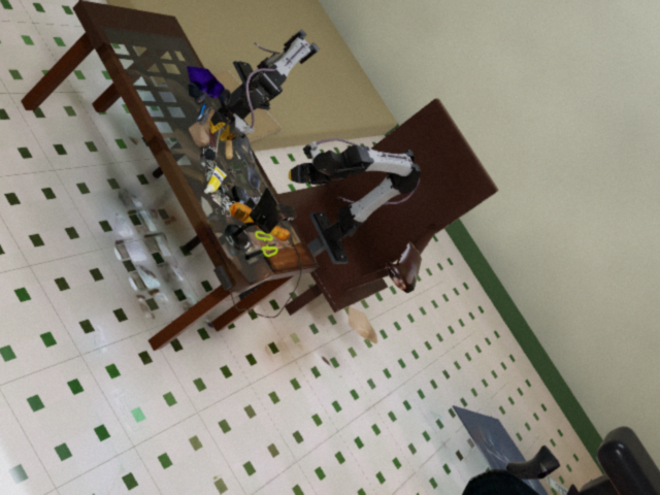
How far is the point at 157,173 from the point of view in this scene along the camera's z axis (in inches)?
138.98

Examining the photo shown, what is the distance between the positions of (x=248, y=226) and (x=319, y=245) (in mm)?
521

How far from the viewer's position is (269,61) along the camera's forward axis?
337.4 centimetres

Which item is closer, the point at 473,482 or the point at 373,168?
the point at 373,168

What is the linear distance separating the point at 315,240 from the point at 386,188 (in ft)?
1.196

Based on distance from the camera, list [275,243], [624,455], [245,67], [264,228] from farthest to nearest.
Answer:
[245,67] → [624,455] → [275,243] → [264,228]

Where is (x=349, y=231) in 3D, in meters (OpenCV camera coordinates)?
(0.067, -0.056, 3.232)

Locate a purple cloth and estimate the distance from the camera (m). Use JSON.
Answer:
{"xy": [202, 80], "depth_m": 3.194}

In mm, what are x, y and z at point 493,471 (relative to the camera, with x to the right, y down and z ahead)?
(631, 866, 3553)

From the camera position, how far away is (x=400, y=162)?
301.1 centimetres

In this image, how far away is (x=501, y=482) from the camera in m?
3.555

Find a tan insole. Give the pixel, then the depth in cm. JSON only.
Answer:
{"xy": [201, 136], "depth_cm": 302.8}

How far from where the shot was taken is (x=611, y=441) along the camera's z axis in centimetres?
329.4

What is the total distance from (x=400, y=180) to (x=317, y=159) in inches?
13.34

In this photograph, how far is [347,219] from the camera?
321.9cm

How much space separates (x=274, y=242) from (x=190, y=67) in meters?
0.703

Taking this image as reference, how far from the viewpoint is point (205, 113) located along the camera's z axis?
10.270 ft

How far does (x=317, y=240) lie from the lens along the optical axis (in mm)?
3328

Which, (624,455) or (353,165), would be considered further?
(624,455)
